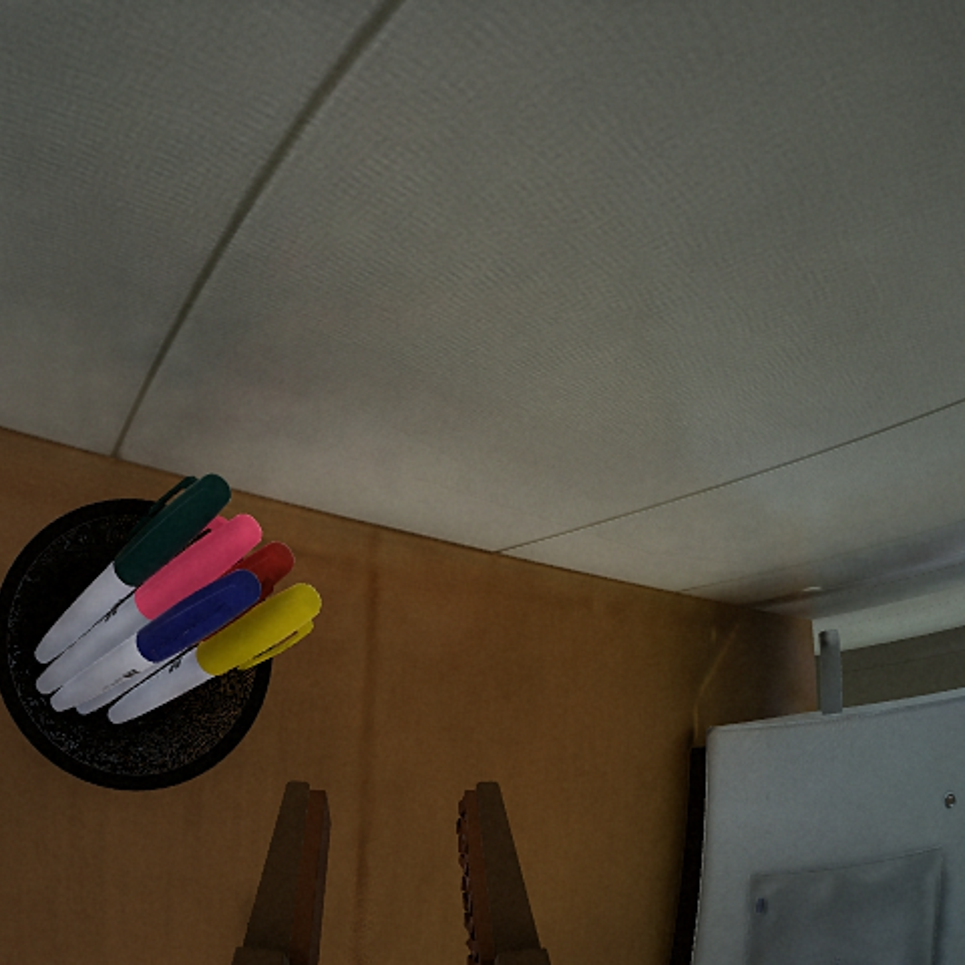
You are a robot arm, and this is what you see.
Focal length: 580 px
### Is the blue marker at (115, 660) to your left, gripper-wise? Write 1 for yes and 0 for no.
1

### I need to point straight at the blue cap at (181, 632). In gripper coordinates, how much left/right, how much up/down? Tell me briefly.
Move the gripper 64 millimetres left and 11 millimetres down.

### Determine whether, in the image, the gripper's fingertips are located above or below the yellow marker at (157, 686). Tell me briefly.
In the image, the gripper's fingertips are below the yellow marker at (157, 686).

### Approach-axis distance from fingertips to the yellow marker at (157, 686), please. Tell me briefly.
Estimated 84 millimetres.

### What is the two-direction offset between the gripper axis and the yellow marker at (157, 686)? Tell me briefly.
It's 89 millimetres left and 54 millimetres down.

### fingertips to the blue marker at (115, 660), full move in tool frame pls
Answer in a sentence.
It's 97 millimetres left, 34 millimetres down and 74 millimetres forward in the gripper's frame.

